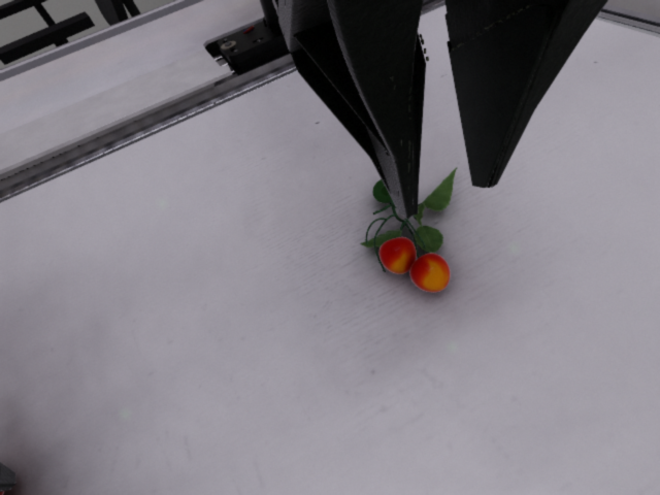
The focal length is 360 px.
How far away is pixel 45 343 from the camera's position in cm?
26.6

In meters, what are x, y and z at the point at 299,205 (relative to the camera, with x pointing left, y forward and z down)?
(0.025, 0.302, -0.035)

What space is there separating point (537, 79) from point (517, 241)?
0.505 feet

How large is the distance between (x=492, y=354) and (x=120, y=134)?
0.47 metres

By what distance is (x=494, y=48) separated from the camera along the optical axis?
118 mm

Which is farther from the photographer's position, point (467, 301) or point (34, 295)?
point (34, 295)

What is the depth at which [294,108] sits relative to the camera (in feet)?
1.30

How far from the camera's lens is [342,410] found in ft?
0.65

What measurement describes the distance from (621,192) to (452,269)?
0.432ft

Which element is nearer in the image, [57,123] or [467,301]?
[467,301]

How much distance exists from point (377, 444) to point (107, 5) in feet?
5.16

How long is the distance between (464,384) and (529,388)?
0.03m

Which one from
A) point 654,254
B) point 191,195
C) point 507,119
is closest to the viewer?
point 507,119

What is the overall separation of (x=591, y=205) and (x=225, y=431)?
275 mm

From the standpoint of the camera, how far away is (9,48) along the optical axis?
3.229 ft

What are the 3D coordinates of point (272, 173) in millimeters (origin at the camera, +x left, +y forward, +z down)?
(53, 335, -68)

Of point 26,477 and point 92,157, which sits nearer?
point 26,477

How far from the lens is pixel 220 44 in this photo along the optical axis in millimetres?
486

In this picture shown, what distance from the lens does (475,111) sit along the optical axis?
140 mm

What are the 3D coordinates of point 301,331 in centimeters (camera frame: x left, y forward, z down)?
(1.8, 23.2, 5.4)

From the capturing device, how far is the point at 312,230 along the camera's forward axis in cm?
28.3

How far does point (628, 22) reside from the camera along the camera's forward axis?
0.40 metres

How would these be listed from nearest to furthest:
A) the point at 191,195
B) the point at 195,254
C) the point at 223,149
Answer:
the point at 195,254, the point at 191,195, the point at 223,149
